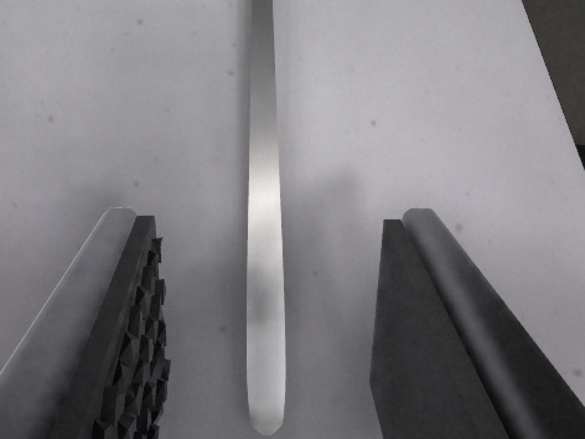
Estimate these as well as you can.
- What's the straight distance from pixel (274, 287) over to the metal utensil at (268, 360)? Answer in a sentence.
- Going straight from pixel (274, 287) to the metal utensil at (268, 360) covers 0.5 inches.
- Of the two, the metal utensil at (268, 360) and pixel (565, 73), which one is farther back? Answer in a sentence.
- Of the metal utensil at (268, 360) and pixel (565, 73), the one with the larger depth is pixel (565, 73).
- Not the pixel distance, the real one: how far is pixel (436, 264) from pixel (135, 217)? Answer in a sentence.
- The actual distance between pixel (436, 264) and pixel (135, 217) is close to 1.4 inches.
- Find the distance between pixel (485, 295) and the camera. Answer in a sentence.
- Pixel (485, 295) lies at roughly 2.4 inches from the camera.
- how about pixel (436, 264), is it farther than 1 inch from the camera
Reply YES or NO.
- YES.
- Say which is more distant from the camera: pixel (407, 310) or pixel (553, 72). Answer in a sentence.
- Of pixel (407, 310) and pixel (553, 72), the one sitting further away is pixel (553, 72).
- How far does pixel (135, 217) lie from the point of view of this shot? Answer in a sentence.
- The distance from the camera to pixel (135, 217) comes out to 3.1 inches.
